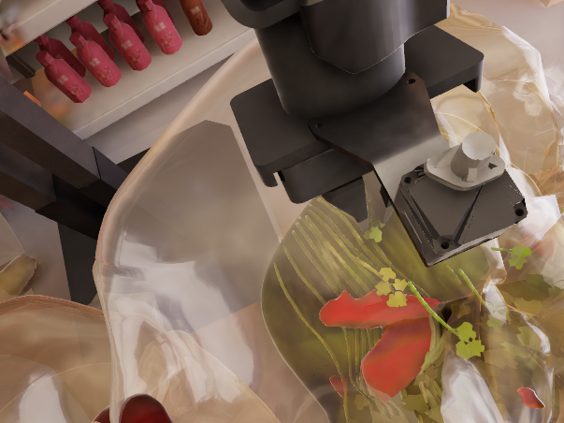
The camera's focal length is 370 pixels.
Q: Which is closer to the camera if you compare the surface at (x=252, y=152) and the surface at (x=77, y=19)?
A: surface at (x=252, y=152)
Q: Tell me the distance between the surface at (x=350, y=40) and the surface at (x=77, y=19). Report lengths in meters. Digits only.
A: 1.561
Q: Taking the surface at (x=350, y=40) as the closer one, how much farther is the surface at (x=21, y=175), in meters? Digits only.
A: 0.512
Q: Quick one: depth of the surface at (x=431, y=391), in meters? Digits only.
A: 0.200
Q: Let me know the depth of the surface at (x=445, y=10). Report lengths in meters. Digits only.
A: 0.138
